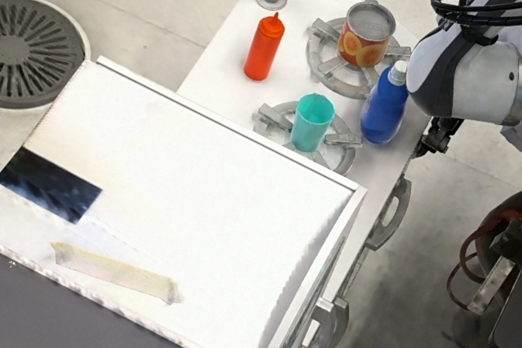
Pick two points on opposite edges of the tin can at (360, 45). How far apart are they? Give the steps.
Actual size ≈ 6.3 cm
Edge pixels: (338, 38), (384, 54)
Size in pixels = √((384 - 338)² + (54 - 38)²) = 49 px
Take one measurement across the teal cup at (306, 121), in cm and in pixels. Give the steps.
Actual size ≈ 4.4 cm
Edge pixels: (294, 115), (326, 131)
Size in pixels = √((326 - 294)² + (131 - 115)²) = 36 px
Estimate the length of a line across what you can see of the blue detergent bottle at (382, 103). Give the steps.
Actual size ≈ 5.4 cm
Edge pixels: (366, 97), (404, 113)
Size in pixels = √((404 - 366)² + (113 - 97)²) = 41 px
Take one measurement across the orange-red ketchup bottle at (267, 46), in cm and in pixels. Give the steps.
Actual size ≈ 3.4 cm
Edge pixels: (252, 40), (277, 50)
Size in pixels = √((277 - 252)² + (50 - 40)²) = 27 px
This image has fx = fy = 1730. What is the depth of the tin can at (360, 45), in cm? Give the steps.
Distance from the camera = focal length · actual size / size in pixels = 1730 · 6.3 / 49 = 222.4 cm
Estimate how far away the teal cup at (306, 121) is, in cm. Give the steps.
Distance from the camera = focal length · actual size / size in pixels = 1730 · 4.4 / 36 = 211.4 cm
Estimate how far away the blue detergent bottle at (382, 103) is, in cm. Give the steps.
Distance from the camera = focal length · actual size / size in pixels = 1730 · 5.4 / 41 = 227.9 cm
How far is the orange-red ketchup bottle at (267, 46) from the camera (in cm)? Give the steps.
Distance from the camera = focal length · actual size / size in pixels = 1730 · 3.4 / 27 = 217.9 cm
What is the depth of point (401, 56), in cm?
229.3
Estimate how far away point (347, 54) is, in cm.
225.8
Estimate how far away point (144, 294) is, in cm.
158.4
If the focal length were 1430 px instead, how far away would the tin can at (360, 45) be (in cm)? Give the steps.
Distance from the camera = focal length · actual size / size in pixels = 1430 · 6.3 / 49 = 183.9 cm
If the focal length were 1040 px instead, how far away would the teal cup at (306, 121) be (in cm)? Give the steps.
Distance from the camera = focal length · actual size / size in pixels = 1040 · 4.4 / 36 = 127.1 cm
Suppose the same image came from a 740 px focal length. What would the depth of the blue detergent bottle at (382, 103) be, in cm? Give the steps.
Distance from the camera = focal length · actual size / size in pixels = 740 · 5.4 / 41 = 97.5 cm
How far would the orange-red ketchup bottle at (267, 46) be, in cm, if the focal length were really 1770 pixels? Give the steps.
Distance from the camera = focal length · actual size / size in pixels = 1770 · 3.4 / 27 = 222.9 cm
